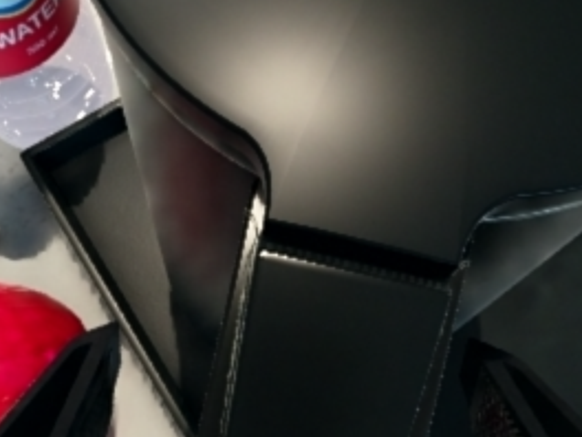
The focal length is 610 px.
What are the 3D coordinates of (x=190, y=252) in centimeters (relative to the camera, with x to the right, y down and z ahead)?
(-2.5, 0.9, 14.9)

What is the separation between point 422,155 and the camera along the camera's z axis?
80 millimetres

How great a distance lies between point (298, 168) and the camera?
7.9 centimetres

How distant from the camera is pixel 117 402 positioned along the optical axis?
9.60 inches

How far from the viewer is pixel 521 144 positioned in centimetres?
8.2

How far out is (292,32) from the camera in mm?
84

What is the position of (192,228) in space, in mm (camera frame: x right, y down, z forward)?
(-22, 3, 131)

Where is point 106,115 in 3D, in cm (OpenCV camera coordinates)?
(-8.1, -4.2, 27.0)

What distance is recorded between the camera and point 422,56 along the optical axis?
0.084 m

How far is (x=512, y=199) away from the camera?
0.263 feet

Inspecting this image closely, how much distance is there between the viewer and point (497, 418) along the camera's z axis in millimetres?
103

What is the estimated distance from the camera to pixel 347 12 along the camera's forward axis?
0.086 metres
